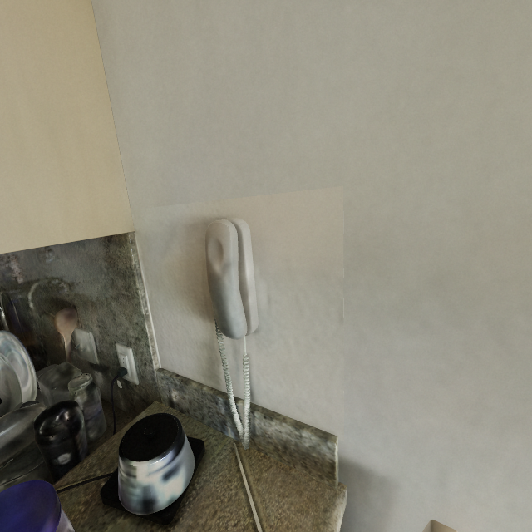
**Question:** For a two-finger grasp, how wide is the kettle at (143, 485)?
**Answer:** Something like 138 millimetres.

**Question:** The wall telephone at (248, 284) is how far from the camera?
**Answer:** I'd estimate 454 millimetres.

